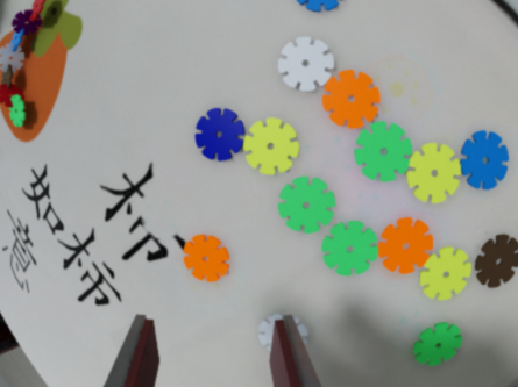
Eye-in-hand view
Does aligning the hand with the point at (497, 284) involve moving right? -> yes
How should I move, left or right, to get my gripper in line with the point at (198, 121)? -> left
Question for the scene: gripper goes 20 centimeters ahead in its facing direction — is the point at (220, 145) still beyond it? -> no
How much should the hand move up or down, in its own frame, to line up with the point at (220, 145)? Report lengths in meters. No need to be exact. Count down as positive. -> -0.06
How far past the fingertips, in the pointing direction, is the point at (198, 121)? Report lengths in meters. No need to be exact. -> 0.11
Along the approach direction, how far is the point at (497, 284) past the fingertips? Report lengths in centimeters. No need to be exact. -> 2
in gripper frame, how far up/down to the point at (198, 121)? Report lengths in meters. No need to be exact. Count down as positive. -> -0.07
